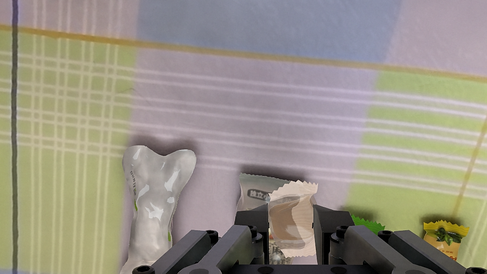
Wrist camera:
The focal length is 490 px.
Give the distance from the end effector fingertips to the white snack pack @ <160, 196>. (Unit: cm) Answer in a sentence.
The white snack pack @ <160, 196> is 9.3 cm away.
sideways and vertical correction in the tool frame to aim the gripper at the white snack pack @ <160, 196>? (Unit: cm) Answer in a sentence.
The sideways and vertical offset from the gripper's axis to the white snack pack @ <160, 196> is 7.3 cm to the left and 1.2 cm down.
